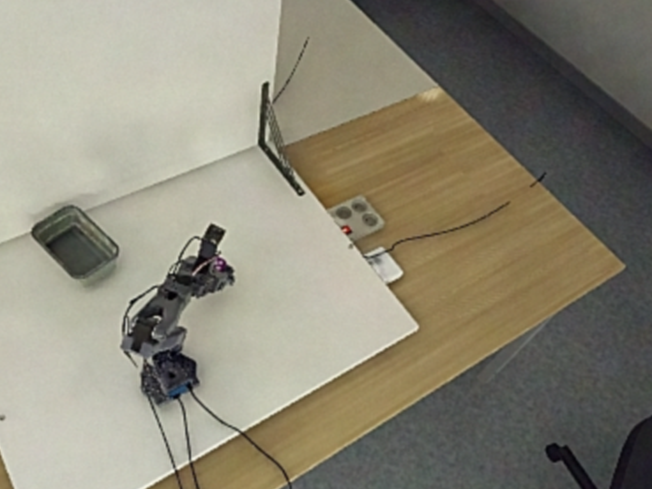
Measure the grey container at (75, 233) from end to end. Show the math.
Actual span ~ 17.5 cm
Endpoints: (48, 215), (106, 273)
Span in the image = sqrt((106 - 48)**2 + (273 - 215)**2) = 82 px
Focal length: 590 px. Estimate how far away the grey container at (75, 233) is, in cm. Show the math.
Distance = focal length * actual span / span in the image = 590 * 17.5 / 82 = 125.9 cm
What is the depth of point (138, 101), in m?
1.163
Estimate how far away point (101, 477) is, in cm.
101.5
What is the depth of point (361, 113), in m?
1.602
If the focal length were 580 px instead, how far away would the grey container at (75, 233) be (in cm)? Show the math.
Distance = focal length * actual span / span in the image = 580 * 17.5 / 82 = 123.8 cm
